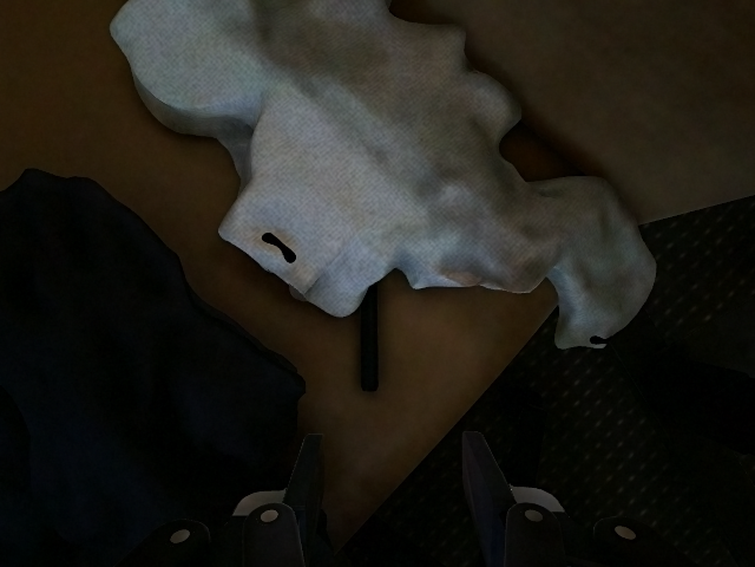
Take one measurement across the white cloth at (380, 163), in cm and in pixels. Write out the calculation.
Real span: about 16.4 cm
Endpoints: (360, 303), (401, 19)
Span in the image = sqrt((401 - 360)^2 + (303 - 19)^2) = 287 px
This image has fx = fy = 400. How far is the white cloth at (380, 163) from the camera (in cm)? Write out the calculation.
Depth = focal length * real span / span in the image = 400 * 16.4 / 287 = 22.9 cm
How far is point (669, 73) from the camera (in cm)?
16.3
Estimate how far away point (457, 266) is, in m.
0.222
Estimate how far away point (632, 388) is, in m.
0.572
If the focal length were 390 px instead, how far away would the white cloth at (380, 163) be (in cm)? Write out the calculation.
Depth = focal length * real span / span in the image = 390 * 16.4 / 287 = 22.3 cm
